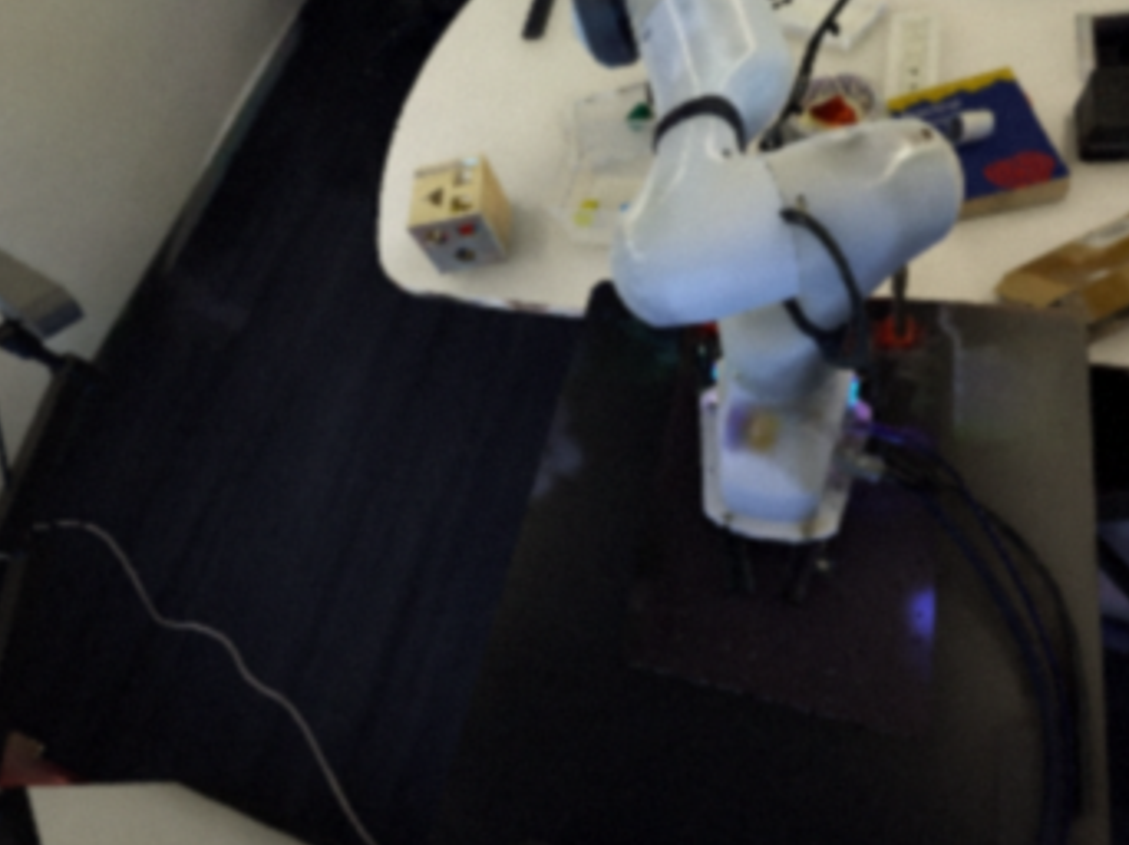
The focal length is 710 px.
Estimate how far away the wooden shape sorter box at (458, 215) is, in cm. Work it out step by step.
True size ~ 19.2 cm
Edge pixels: (448, 162), (468, 266)
Size in the image = sqrt((468 - 448)**2 + (266 - 162)**2) = 106 px
Depth = focal length * true size / size in the image = 710 * 19.2 / 106 = 128.6 cm
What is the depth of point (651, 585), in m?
0.80
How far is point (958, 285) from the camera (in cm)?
102.5
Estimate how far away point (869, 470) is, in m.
0.71
